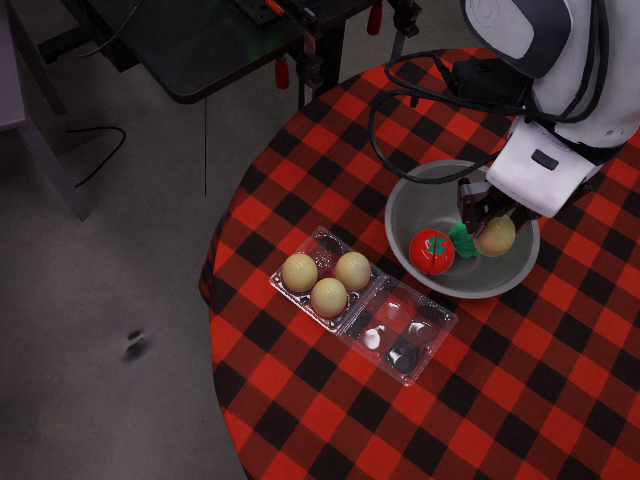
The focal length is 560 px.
For this image, determine the depth of pixel (193, 352). Answer: Approximately 1440 millimeters
What's the range from the camera to the egg @ (348, 265)? Answer: Approximately 683 millimeters
Tell me how much more distant pixel (479, 146) is than the red tomato toy @ (442, 257). Answer: Approximately 136 millimeters
At what distance from the camera does pixel (159, 245) appear? Answer: Approximately 1567 millimeters
Assess if pixel (9, 367) is at a larger distance from the camera than pixel (353, 460). Yes or no? Answer: Yes
